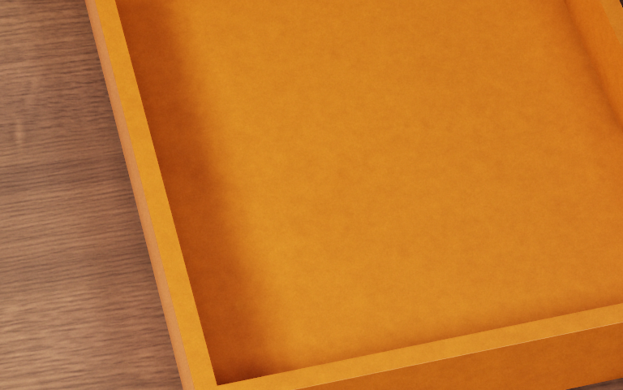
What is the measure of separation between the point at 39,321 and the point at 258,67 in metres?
0.15

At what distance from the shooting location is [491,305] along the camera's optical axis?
0.78 meters

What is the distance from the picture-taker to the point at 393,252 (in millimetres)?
795

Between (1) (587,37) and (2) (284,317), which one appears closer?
(2) (284,317)

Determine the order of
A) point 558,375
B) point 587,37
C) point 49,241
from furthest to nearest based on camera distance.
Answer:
point 587,37, point 49,241, point 558,375

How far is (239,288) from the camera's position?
0.78 m

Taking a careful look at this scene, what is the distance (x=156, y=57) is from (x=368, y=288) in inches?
5.78

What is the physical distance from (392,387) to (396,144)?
13.4 cm

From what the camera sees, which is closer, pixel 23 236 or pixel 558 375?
pixel 558 375

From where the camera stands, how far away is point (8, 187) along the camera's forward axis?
0.82m

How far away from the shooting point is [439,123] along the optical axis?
32.90 inches

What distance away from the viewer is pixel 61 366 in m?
0.77

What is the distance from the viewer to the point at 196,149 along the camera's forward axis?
0.82 meters

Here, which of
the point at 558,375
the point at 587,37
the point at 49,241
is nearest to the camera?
the point at 558,375

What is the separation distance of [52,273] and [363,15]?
0.18m

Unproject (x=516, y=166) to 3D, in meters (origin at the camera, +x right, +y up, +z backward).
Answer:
(0.083, 0.012, -0.823)

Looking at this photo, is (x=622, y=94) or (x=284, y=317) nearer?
(x=284, y=317)

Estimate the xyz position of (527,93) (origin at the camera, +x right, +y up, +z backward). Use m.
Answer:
(0.090, 0.042, -0.847)

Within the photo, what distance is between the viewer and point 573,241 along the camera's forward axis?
800mm

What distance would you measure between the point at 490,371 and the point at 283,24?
0.670ft

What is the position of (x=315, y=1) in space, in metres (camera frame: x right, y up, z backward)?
(0.002, 0.084, -0.877)

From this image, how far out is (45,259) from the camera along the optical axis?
2.611ft

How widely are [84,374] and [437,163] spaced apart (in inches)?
6.65
